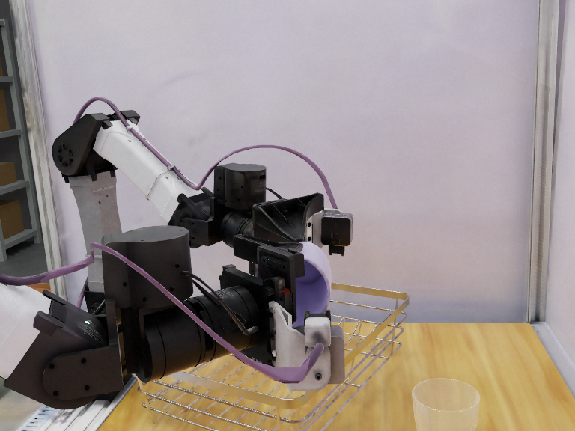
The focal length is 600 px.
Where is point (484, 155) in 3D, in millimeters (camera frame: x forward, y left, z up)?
(1177, -389, 119)

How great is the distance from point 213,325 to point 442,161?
0.815 m

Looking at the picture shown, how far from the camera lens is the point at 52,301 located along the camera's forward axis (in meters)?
0.480

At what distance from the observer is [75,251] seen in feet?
4.493

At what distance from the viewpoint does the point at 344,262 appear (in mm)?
1274

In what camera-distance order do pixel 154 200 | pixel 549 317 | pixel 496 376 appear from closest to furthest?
pixel 154 200, pixel 496 376, pixel 549 317

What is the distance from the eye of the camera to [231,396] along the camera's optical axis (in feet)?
3.158

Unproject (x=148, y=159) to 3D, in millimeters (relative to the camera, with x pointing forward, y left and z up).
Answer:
(886, 206, 84)

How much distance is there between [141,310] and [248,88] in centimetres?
83.3

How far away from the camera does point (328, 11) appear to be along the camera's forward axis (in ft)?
3.822

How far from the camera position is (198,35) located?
1219mm

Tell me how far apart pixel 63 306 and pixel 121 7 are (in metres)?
0.920

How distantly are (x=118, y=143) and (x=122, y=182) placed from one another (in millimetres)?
437

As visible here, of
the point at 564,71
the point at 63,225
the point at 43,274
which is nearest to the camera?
the point at 43,274

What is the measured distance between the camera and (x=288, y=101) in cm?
121.7

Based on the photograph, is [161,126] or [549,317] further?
[161,126]

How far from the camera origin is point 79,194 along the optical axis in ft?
3.158

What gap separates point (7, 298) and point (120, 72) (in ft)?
3.009

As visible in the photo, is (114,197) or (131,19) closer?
(114,197)

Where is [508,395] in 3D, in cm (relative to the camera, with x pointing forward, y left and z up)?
(91.6, -34.0, -27.7)

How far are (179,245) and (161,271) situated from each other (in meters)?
0.025

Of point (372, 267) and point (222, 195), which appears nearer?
point (222, 195)

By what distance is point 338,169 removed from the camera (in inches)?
48.47
